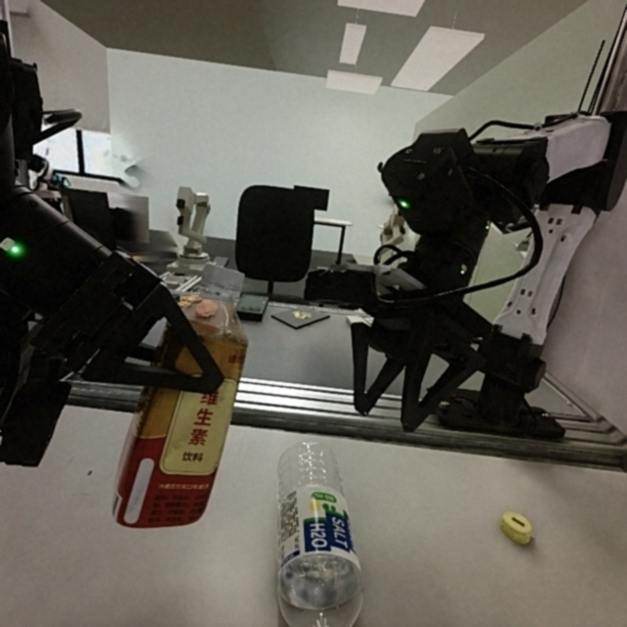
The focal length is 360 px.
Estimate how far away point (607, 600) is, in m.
0.346
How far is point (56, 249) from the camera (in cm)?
20.4
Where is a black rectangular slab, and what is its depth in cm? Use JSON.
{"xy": [245, 311], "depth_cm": 90.2}
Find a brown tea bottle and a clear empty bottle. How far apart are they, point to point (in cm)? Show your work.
Brown tea bottle: pixel (157, 470), depth ≈ 23.8 cm
Clear empty bottle: pixel (336, 578), depth ≈ 27.1 cm
Difference in the image plane ≈ 15.3 cm
Depth difference = 27.1 - 23.8 = 3.3 cm
Straight-line distance = √(difference in the image plane² + depth difference²) = √(15.3² + 3.3²) = 15.7 cm
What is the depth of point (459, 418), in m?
0.568
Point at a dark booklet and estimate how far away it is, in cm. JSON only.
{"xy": [311, 315], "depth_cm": 97.5}
